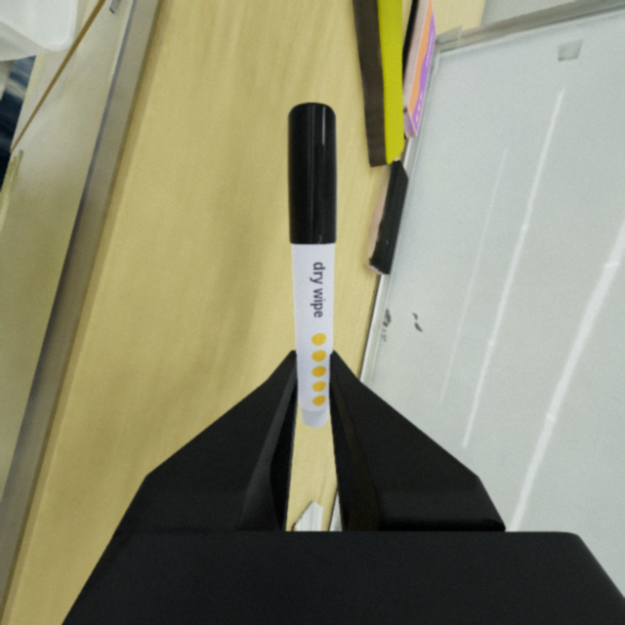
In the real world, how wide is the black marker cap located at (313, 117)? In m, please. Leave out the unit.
0.017
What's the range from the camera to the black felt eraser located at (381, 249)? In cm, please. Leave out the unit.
27.3
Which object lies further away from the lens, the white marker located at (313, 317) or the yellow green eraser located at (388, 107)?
yellow green eraser
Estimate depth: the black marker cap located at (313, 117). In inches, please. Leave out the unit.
2.8
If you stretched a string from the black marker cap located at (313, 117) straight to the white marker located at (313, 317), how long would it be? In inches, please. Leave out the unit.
2.6
